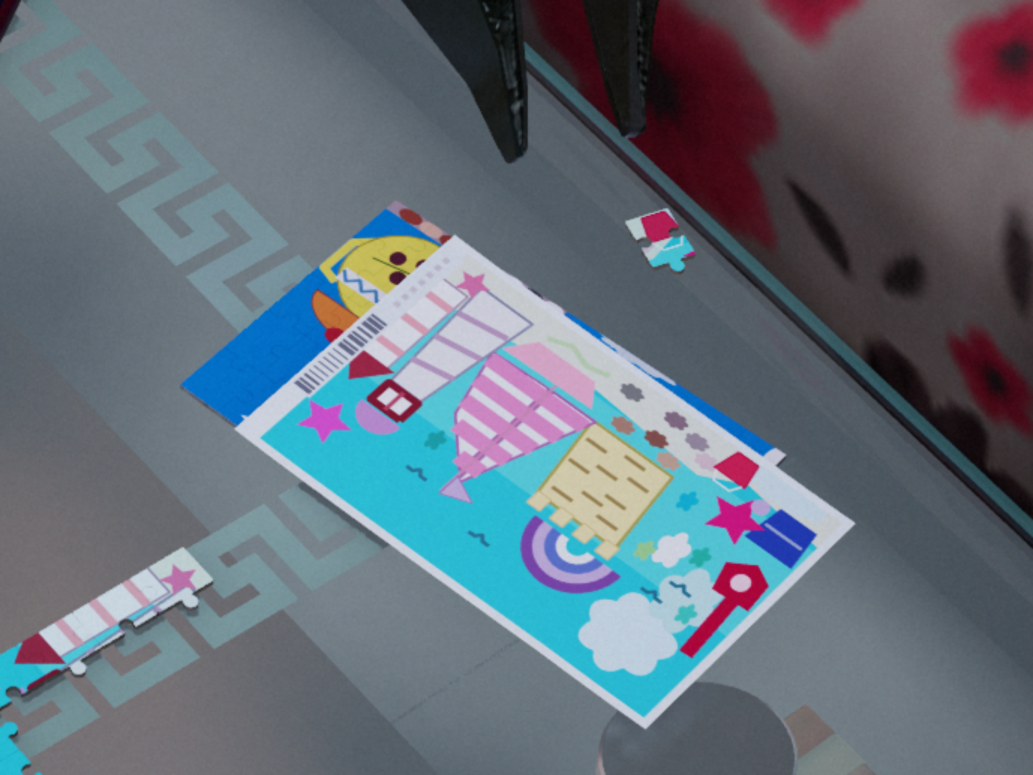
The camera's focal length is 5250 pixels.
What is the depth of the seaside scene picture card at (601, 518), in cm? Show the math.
Actual size ≈ 16.0 cm
Edge pixels: (344, 332), (750, 626)
Size in the image = √((750 - 344)² + (626 - 332)²) = 501 px
Depth = focal length · actual size / size in the image = 5250 · 16.0 / 501 = 167.7 cm
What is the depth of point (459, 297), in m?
1.628
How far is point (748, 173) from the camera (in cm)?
186.9
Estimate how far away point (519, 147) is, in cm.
160.6
